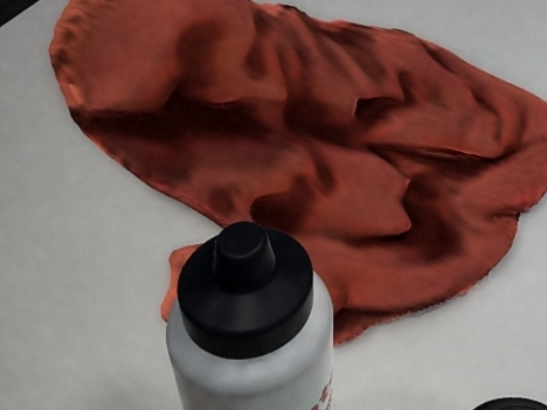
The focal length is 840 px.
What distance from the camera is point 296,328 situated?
16.32 inches

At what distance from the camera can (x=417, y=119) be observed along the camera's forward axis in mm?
779

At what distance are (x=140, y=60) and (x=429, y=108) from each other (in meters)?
0.288

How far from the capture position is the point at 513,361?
63.4 cm

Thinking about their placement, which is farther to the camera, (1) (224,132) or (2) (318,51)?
(2) (318,51)

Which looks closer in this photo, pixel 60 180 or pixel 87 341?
pixel 87 341

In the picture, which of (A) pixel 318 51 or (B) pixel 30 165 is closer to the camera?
(B) pixel 30 165

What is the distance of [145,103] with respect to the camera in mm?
803

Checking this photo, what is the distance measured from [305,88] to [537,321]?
1.039ft

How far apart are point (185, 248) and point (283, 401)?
291mm

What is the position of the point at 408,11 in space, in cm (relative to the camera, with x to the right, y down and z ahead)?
(14.8, -21.2, 90.7)

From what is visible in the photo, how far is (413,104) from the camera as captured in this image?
805 millimetres

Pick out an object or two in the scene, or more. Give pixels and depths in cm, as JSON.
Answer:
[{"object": "red cloth", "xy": [311, 145], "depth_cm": 77.3}]

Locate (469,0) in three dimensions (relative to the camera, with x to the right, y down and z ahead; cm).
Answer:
(21.8, -22.8, 91.7)

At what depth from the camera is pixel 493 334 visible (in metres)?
0.649

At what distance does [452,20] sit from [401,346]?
1.344 ft

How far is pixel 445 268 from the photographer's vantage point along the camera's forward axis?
2.244ft

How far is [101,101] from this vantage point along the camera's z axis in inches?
31.55
